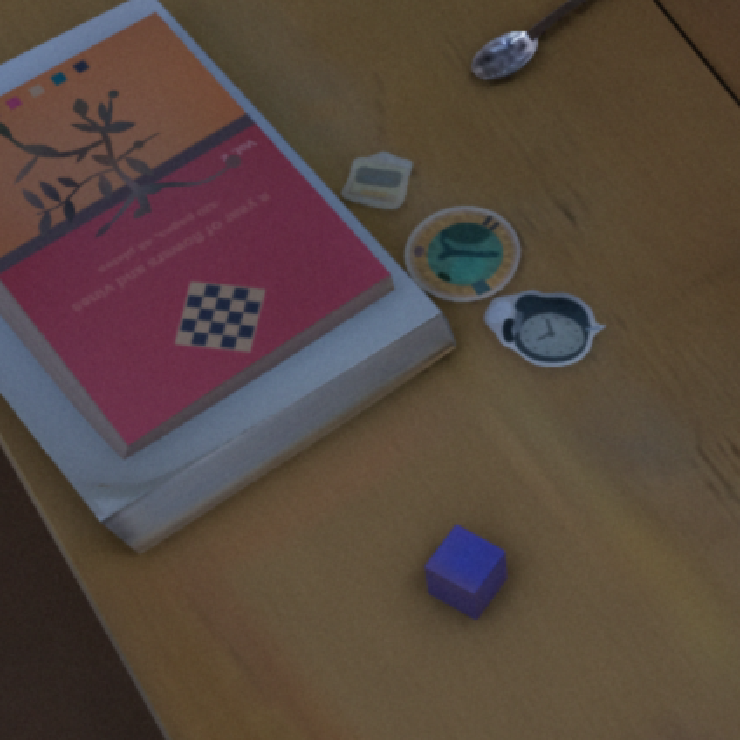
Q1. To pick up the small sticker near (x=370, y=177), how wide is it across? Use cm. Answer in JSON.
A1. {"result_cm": 3}

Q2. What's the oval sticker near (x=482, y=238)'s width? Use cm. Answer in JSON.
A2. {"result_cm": 6}

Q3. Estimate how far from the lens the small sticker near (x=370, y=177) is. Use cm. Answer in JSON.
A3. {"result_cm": 135}

